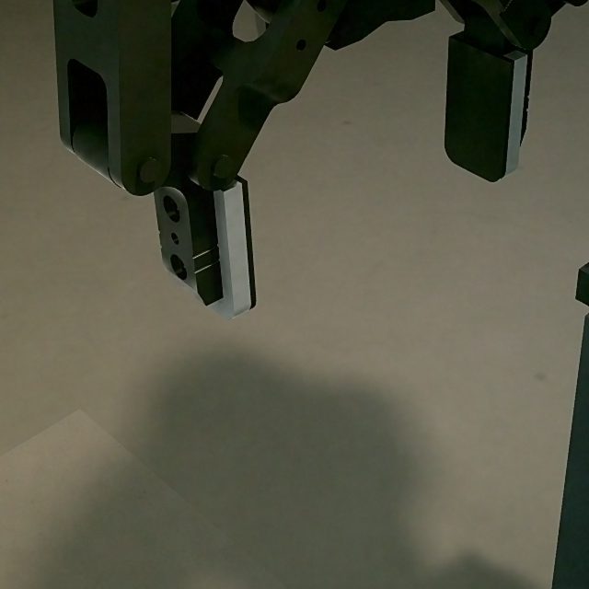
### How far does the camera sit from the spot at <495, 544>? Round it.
I'd estimate 1.6 meters.

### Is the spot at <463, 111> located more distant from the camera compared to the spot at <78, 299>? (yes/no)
No

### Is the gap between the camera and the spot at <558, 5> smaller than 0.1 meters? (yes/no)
No

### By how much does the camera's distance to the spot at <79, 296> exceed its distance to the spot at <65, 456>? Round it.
Depth difference is 0.3 meters.

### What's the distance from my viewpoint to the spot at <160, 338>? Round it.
1.9 meters, roughly.

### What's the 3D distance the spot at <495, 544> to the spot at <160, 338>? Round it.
I get 0.7 meters.

